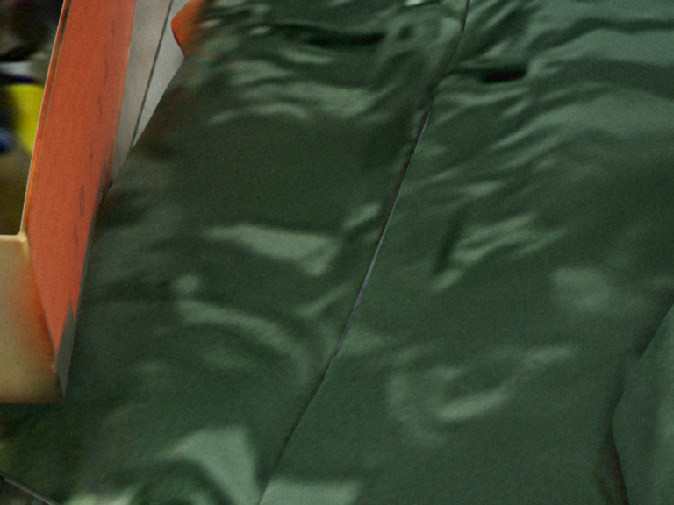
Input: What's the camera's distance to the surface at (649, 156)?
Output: approximately 778 millimetres
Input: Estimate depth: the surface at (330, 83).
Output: approximately 803 millimetres
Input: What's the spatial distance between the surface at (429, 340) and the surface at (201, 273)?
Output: approximately 91 millimetres
